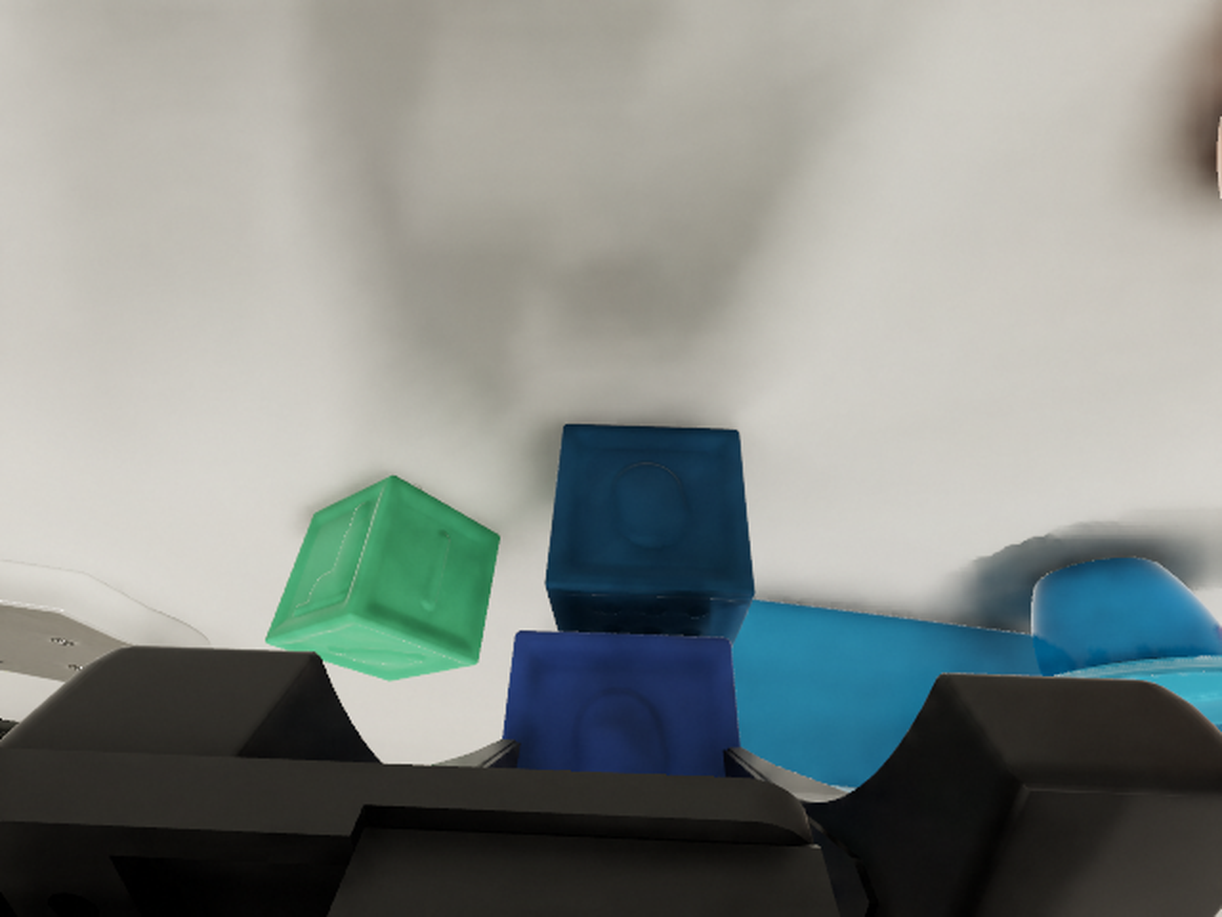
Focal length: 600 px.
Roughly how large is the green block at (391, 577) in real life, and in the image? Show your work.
Physical size ≈ 7.5 cm
Edges: (300, 550), (488, 607)
Size in the image = √((488 − 300)² + (607 − 550)²) = 196 px
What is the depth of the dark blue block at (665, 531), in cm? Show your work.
Physical size ≈ 5.3 cm
Edges: (552, 522), (749, 539)
Size in the image = √((749 − 552)² + (539 − 522)²) = 198 px
Distance from the camera = focal length × physical size / size in the image = 600 × 5.3 / 198 = 16.1 cm
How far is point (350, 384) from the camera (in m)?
0.17
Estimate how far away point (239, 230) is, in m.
0.13
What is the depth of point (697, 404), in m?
0.17
